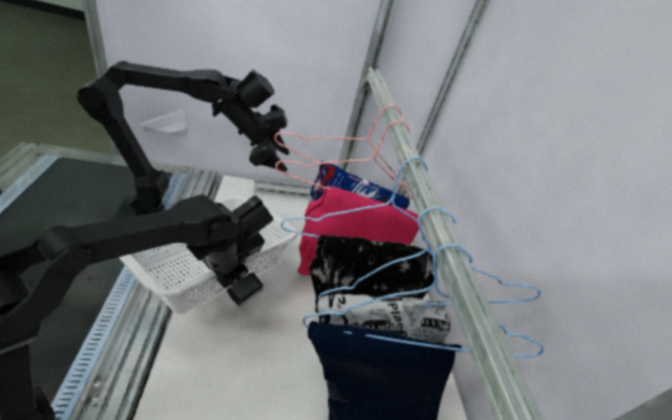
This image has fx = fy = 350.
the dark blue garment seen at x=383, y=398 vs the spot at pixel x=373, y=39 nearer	dark blue garment seen at x=383, y=398
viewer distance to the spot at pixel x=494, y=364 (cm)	32.4
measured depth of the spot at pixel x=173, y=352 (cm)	77.7
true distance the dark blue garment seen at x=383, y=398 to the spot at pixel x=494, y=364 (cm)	38.7
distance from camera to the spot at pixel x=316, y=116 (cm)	122.3
